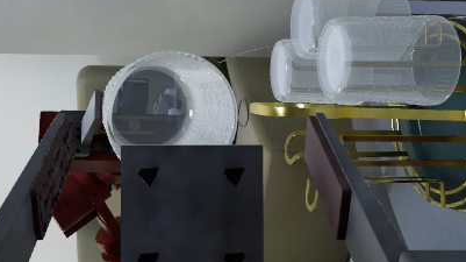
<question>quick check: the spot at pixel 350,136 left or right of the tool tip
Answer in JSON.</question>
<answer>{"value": "right"}</answer>
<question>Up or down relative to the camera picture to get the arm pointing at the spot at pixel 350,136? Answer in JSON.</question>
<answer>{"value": "down"}</answer>
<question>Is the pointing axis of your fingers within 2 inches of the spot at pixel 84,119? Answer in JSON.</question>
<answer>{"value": false}</answer>
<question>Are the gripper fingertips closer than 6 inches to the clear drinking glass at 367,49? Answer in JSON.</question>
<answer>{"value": false}</answer>
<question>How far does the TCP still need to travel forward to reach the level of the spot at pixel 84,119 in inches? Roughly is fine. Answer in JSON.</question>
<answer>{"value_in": 8}</answer>
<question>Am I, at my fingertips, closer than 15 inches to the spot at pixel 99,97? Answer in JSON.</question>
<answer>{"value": true}</answer>
